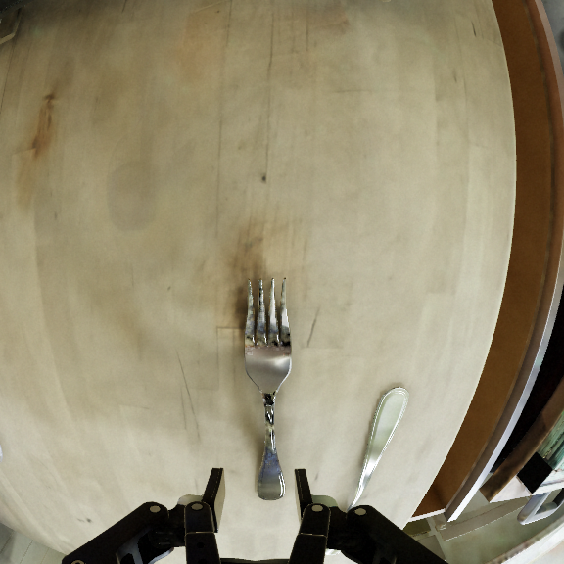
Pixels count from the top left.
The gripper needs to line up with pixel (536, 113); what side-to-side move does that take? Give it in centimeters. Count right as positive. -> 28.3
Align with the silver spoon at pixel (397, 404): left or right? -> right
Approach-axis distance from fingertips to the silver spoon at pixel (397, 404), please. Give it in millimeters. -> 17
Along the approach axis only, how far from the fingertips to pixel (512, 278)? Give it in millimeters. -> 93
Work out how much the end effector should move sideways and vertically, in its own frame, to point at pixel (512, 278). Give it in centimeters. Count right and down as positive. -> [27.6, -12.9]
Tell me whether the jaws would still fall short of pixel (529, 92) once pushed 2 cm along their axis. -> no
